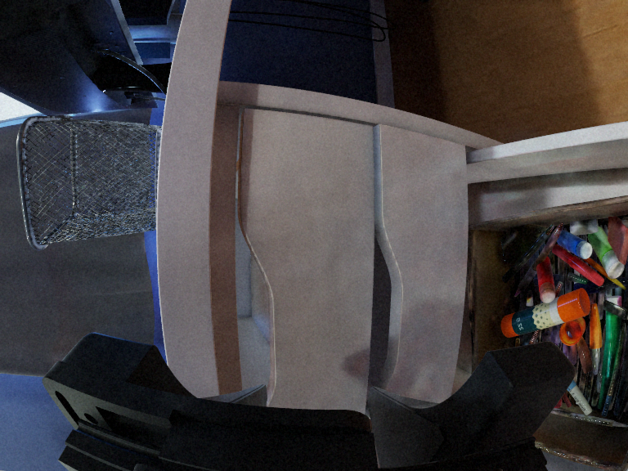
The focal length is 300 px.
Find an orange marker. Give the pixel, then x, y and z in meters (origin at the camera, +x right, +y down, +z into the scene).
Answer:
(594, 345), at (0.271, 0.107, 0.182)

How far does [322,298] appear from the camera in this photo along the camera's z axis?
20.9 centimetres

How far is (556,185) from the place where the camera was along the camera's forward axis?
0.871 ft

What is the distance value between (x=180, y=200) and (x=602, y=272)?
344 millimetres

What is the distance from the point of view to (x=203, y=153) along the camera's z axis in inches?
6.30

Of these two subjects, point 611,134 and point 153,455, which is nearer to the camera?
point 153,455

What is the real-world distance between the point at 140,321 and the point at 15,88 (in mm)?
687

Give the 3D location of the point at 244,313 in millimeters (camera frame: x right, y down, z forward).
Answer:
(-172, 194, 709)

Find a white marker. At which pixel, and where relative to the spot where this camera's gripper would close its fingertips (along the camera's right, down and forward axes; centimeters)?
[586,410], offset (27.1, 8.9, 2.4)

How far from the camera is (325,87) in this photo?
1.000m

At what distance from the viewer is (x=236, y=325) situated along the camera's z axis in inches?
7.45

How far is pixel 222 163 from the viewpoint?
0.183 metres

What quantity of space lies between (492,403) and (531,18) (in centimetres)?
91.6

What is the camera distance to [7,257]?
1.757ft

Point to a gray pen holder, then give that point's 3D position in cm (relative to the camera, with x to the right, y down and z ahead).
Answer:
(30, 239), at (-19.9, 0.3, 14.1)

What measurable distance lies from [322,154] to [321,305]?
0.108 meters

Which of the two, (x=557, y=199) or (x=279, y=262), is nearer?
(x=279, y=262)

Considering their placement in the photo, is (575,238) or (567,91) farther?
(567,91)

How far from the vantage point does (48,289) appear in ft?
2.081

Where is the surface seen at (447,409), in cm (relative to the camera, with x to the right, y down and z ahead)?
(3.3, 4.3, 6.0)
